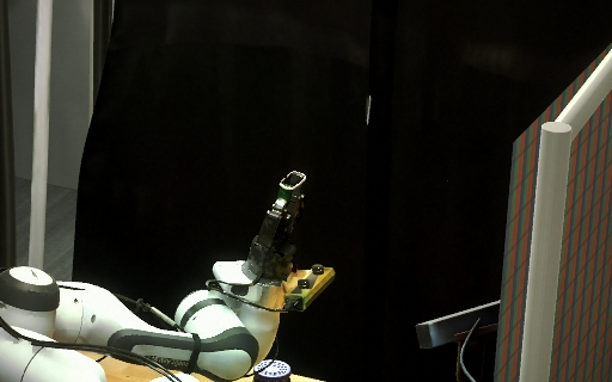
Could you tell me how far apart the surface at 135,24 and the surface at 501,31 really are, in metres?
0.69 m
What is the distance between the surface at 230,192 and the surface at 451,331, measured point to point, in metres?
1.18 m
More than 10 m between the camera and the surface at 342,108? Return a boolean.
false
